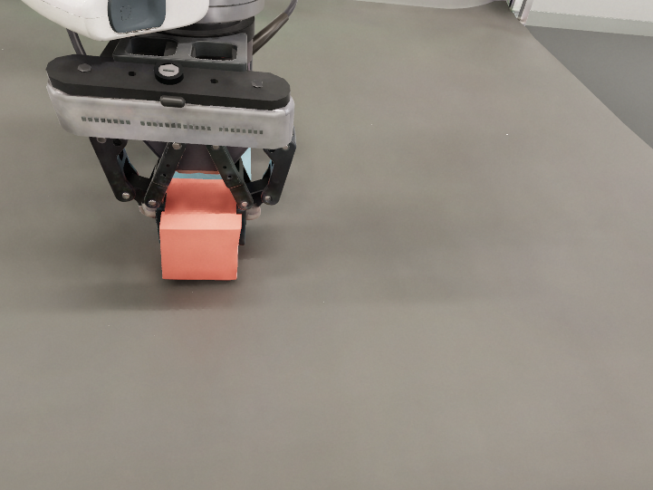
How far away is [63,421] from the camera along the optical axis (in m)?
0.329

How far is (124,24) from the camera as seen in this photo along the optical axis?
252 mm

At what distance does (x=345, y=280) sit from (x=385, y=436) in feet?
0.475

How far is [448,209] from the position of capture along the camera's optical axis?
0.548 meters

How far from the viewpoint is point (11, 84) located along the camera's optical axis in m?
0.640

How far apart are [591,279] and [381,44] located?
572 millimetres

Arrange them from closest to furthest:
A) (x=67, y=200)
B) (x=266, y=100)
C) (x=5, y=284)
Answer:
(x=266, y=100) < (x=5, y=284) < (x=67, y=200)

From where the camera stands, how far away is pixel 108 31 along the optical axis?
9.77 inches

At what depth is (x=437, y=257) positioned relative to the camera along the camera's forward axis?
19.19 inches

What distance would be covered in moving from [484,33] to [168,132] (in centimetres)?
89.6

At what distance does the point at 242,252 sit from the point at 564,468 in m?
0.297

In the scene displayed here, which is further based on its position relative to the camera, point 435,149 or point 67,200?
point 435,149

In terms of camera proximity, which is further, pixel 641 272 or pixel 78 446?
pixel 641 272

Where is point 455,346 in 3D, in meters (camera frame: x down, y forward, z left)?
(0.080, 0.409, -0.101)

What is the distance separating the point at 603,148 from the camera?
696mm

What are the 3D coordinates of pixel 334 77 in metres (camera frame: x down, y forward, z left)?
(-0.247, 0.767, -0.012)

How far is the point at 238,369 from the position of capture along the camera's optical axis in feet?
1.218
